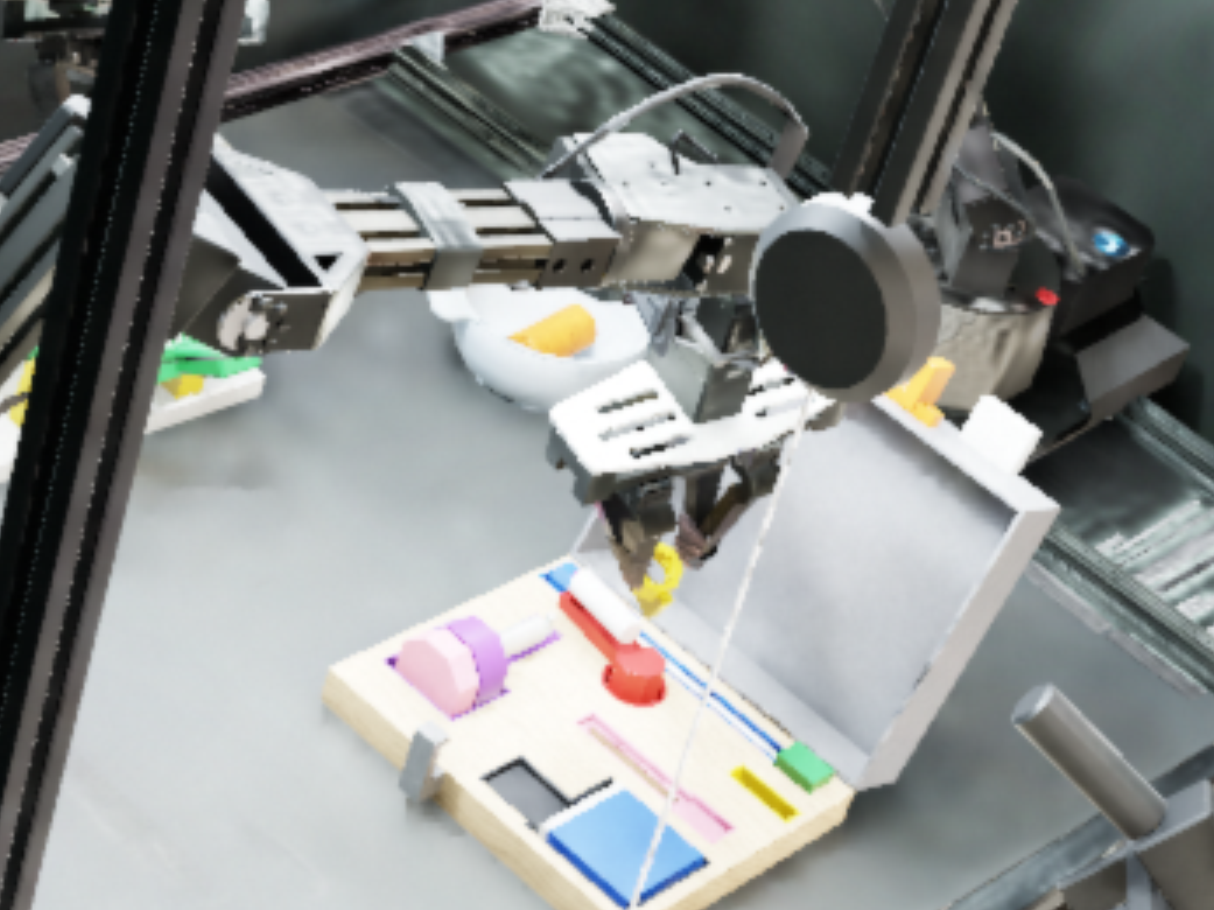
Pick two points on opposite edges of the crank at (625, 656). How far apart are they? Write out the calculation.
Real size ≈ 8.0 cm
Edge pixels: (573, 575), (654, 701)
Apparent size = √((654 - 573)² + (701 - 575)²) = 150 px
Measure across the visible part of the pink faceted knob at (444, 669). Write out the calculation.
Real size ≈ 4.3 cm
Edge pixels: (409, 639), (475, 696)
Apparent size = √((475 - 409)² + (696 - 639)²) = 87 px
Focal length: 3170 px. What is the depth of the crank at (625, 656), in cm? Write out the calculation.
Distance from the camera = focal length · real size / apparent size = 3170 · 8.0 / 150 = 169.1 cm
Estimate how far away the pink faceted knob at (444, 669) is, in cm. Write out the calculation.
Distance from the camera = focal length · real size / apparent size = 3170 · 4.3 / 87 = 156.7 cm
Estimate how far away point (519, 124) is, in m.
2.070
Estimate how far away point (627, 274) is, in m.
1.356
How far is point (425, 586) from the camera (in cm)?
169.4
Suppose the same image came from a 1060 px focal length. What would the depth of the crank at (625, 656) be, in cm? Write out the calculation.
Distance from the camera = focal length · real size / apparent size = 1060 · 8.0 / 150 = 56.5 cm
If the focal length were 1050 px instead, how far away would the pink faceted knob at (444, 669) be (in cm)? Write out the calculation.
Distance from the camera = focal length · real size / apparent size = 1050 · 4.3 / 87 = 51.9 cm
